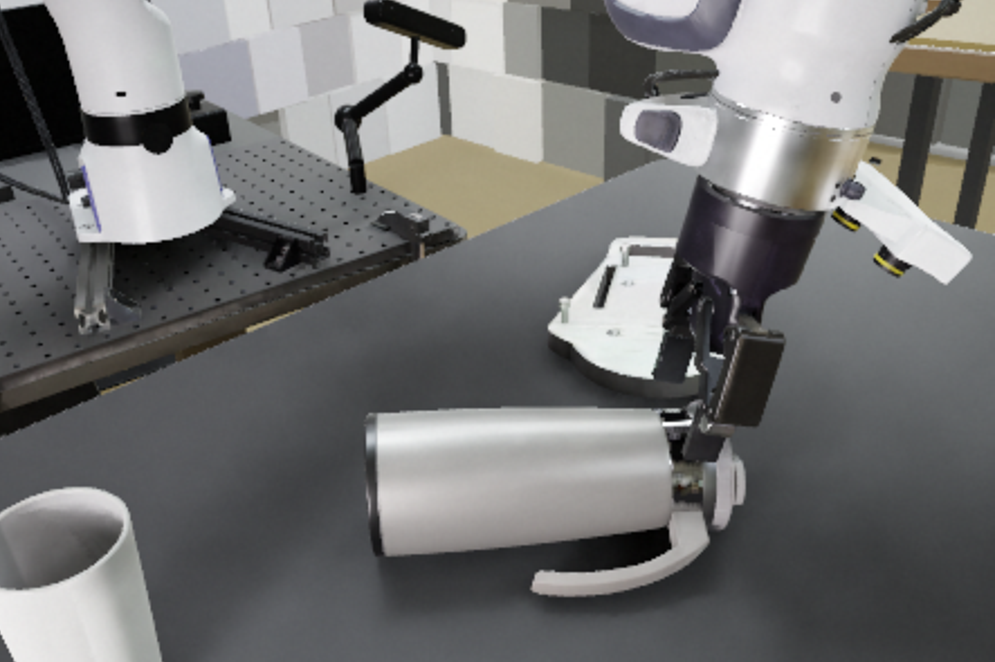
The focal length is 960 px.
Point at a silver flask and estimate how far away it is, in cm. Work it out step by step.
Location: (470, 499)
Endpoints: (366, 504), (716, 500)
Size in pixels = √((716 - 366)² + (504 - 500)²) = 350 px
Physical size ≈ 22.4 cm
Distance = focal length × physical size / size in pixels = 960 × 22.4 / 350 = 61.4 cm
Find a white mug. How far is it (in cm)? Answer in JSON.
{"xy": [77, 604], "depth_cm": 48.7}
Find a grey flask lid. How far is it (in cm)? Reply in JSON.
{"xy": [728, 474], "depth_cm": 60.5}
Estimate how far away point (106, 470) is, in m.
0.77
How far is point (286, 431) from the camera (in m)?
0.80
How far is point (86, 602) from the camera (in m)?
0.49
